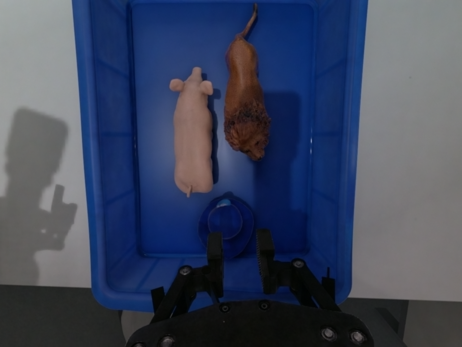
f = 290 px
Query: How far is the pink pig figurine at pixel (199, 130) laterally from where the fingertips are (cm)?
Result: It's 2.6cm to the left.
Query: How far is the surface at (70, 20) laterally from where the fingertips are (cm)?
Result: It's 13.6cm to the left.
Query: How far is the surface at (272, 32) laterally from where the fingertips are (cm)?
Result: It's 3.4cm to the right.
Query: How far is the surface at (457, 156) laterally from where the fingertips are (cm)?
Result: It's 20.3cm to the right.
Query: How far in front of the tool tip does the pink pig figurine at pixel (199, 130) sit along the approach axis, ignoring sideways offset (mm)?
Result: About 68mm along the axis.
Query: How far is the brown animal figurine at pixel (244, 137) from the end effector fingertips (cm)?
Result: Close to 6.6cm.
